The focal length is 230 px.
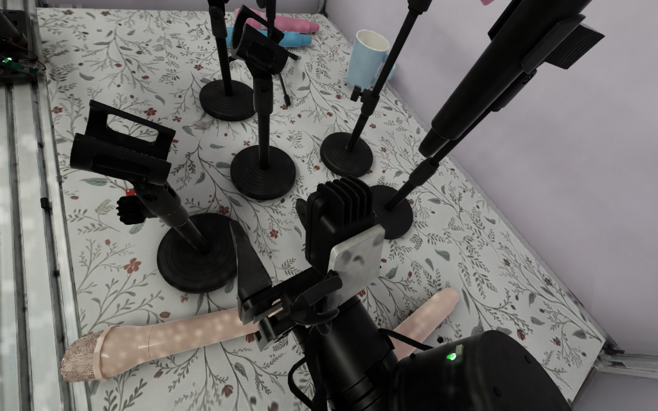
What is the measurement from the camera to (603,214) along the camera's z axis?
388 millimetres

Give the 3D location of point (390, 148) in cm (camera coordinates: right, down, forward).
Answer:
(14.3, -13.4, 52.8)

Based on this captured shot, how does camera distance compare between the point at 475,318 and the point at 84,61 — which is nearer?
the point at 475,318

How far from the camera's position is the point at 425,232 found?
43.7cm

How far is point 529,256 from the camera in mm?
473

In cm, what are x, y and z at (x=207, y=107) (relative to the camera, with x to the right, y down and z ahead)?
(-23.2, -18.8, 43.3)

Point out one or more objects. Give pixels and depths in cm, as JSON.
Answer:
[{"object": "black microphone", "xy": [450, 126], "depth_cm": 21.8}, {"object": "short black stand", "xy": [217, 101], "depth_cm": 44.3}, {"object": "beige microphone", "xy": [145, 347], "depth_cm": 23.3}]

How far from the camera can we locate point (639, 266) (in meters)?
0.372

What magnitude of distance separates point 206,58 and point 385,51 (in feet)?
1.347

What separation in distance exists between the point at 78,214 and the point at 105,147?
0.291 meters

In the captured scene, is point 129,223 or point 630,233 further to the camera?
point 630,233

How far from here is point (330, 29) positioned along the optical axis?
729 mm

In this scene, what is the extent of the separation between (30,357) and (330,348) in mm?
336

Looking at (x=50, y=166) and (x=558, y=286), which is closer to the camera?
(x=50, y=166)

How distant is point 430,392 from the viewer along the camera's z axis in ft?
0.343

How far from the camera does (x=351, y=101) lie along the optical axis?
575 millimetres

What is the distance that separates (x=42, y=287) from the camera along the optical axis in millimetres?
267

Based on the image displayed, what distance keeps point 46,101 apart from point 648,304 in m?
1.059
